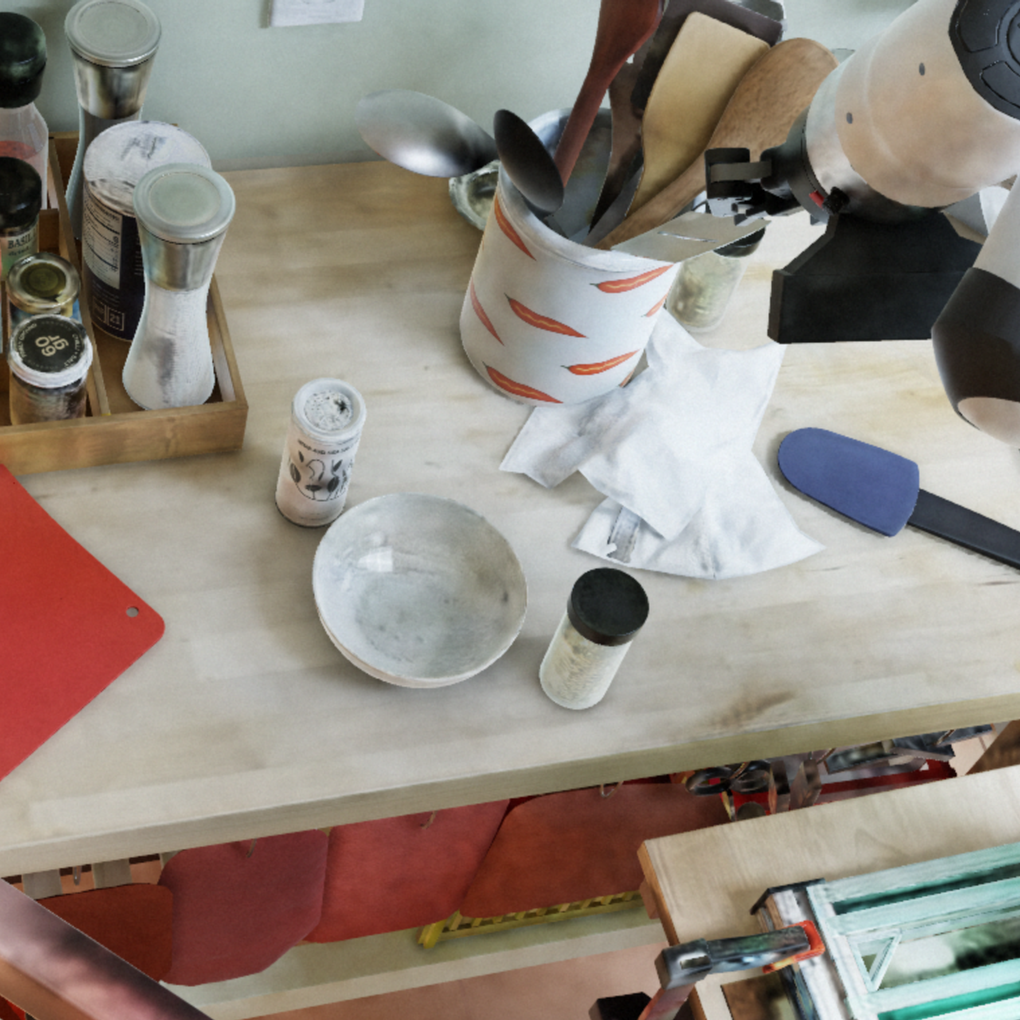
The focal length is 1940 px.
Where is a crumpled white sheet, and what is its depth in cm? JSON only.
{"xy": [624, 445], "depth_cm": 135.8}
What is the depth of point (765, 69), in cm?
124.5
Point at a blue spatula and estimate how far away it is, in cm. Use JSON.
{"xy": [848, 483], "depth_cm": 142.5}
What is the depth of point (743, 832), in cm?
132.4
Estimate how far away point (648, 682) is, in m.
1.315
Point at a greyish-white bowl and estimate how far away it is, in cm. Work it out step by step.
Position in the image: (457, 608)
Opposite edges: (342, 513), (491, 662)
Size in pixels = sqrt((491 - 342)^2 + (662 - 513)^2) = 211 px
Physical size: about 14.0 cm
Distance from the camera = focal length * physical size / size in pixels = 1940 * 14.0 / 211 = 128.7 cm
